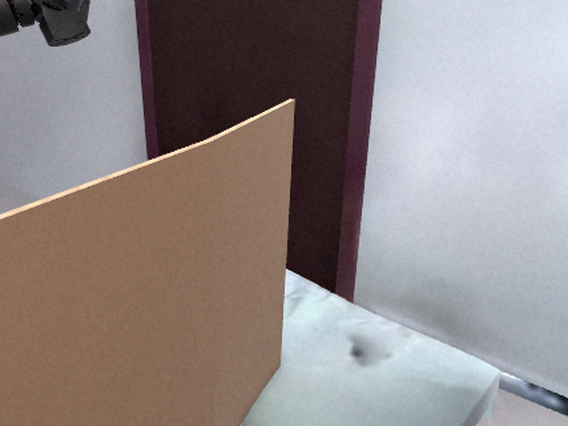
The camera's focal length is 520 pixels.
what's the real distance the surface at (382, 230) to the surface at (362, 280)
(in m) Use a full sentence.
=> The 3D distance between the surface at (382, 230) and the surface at (362, 280) comes to 0.20 meters.
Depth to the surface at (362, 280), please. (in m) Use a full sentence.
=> The surface at (362, 280) has a depth from the camera of 1.70 meters.
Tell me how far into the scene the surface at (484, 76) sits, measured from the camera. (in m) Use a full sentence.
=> In this image, the depth of the surface at (484, 76) is roughly 1.28 meters.
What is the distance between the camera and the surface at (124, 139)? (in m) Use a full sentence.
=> The photo places the surface at (124, 139) at a depth of 2.19 meters.
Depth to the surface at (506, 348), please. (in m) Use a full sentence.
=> The photo places the surface at (506, 348) at a depth of 1.47 meters.
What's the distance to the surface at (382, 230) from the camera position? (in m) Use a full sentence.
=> Seen from the camera, the surface at (382, 230) lies at a depth of 1.59 meters.
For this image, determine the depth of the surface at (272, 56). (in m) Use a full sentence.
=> The surface at (272, 56) appears at a camera distance of 1.61 meters.
